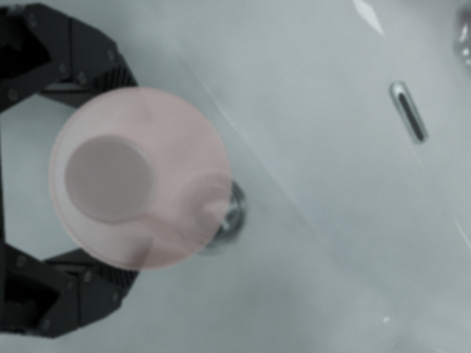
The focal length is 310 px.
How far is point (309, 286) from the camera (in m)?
0.31
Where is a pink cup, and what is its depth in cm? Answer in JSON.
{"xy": [133, 206], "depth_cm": 22.1}
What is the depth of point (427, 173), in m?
0.20
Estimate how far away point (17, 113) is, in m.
0.18
